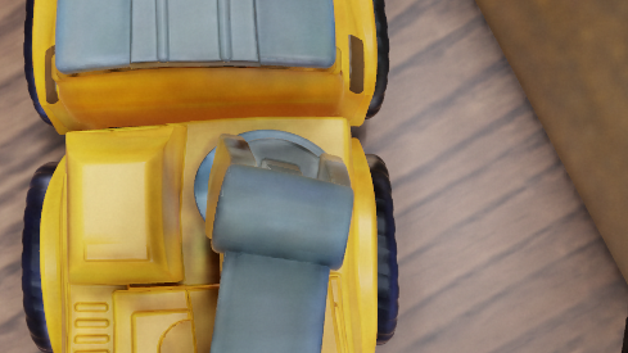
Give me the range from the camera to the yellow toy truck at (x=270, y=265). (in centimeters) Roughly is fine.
About 13 centimeters.
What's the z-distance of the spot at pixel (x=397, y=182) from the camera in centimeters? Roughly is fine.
Depth: 22 centimeters.
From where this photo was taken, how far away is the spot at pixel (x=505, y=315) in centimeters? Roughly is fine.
21 centimeters or so.
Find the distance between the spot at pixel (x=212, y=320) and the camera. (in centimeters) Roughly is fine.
Its depth is about 16 centimeters.
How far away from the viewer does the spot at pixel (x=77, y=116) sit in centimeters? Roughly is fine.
Approximately 18 centimeters.
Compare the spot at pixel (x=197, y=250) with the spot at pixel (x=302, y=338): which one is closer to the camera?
Closer: the spot at pixel (x=302, y=338)
